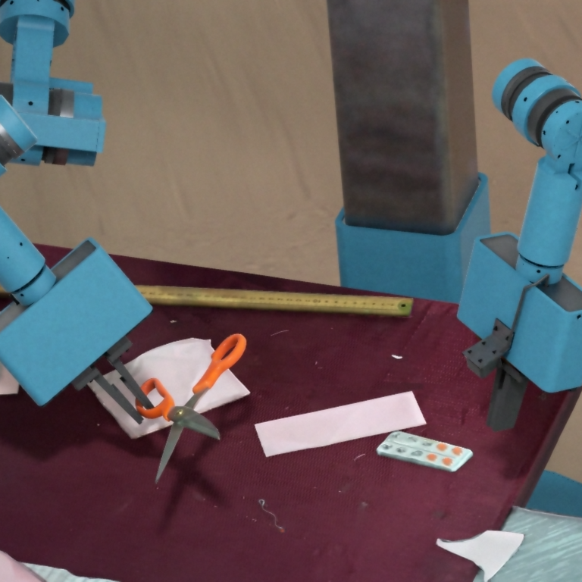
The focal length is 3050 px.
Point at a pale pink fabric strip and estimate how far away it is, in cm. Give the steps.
Pixel: (337, 426)
Opposite edges: (260, 441), (418, 407)
Size in pixels = √((418 - 260)² + (441 - 407)²) = 162 px
True size ≈ 16.2 cm
Distance from the camera = focal length · true size / size in pixels = 3050 · 16.2 / 162 = 305.0 cm
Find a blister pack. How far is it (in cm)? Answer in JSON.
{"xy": [395, 445], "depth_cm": 299.1}
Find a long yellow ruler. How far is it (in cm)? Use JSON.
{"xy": [261, 301], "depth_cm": 321.8}
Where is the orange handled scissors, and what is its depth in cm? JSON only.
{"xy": [182, 415], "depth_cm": 285.8}
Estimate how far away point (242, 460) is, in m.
2.99
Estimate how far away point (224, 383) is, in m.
3.10
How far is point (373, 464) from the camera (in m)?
2.97
